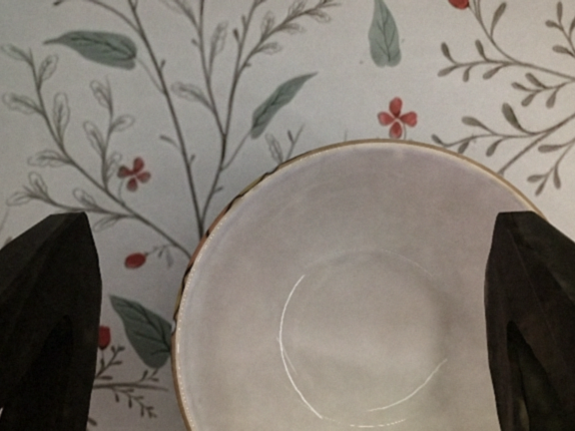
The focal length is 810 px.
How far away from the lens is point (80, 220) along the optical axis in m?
0.099

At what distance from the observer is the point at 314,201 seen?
0.844 ft

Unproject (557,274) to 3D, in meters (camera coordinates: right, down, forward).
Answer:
(0.027, 0.006, 0.080)

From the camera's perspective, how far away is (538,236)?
0.090 meters

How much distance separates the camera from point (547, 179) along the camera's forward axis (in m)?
0.311

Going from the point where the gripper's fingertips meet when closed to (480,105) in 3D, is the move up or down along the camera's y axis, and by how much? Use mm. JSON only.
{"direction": "up", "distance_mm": 49}

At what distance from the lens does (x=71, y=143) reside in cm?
31.1

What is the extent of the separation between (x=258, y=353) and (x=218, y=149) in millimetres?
85

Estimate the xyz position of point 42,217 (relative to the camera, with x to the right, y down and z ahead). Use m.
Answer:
(-0.093, 0.001, 0.309)

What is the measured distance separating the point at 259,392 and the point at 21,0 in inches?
6.96

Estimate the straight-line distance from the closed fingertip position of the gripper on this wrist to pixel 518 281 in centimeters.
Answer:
2.9

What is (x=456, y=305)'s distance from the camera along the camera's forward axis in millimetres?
275

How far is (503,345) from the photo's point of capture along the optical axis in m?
0.096

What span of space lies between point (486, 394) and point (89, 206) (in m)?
0.161

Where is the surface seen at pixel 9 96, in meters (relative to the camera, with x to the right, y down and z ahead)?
(-0.106, -0.046, 0.313)

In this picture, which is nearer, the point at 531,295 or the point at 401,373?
the point at 531,295

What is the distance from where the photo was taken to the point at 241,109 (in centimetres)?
31.3

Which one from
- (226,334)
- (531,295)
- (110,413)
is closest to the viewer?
(531,295)

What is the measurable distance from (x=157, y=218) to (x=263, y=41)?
8.0 centimetres

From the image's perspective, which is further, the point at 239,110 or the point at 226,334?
the point at 239,110

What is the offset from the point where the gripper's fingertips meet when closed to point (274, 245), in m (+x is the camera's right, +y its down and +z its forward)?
(-0.005, 0.004, 0.162)

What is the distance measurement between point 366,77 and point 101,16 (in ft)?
0.347

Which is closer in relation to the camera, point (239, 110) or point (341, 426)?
point (341, 426)

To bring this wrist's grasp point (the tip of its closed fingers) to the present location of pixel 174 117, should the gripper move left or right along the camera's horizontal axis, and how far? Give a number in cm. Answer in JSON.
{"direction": "left", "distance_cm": 4.5}

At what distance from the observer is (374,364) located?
0.906 ft

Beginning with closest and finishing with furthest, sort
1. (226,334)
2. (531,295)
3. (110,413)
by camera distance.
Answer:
(531,295) < (226,334) < (110,413)

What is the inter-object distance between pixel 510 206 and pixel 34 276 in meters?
0.172
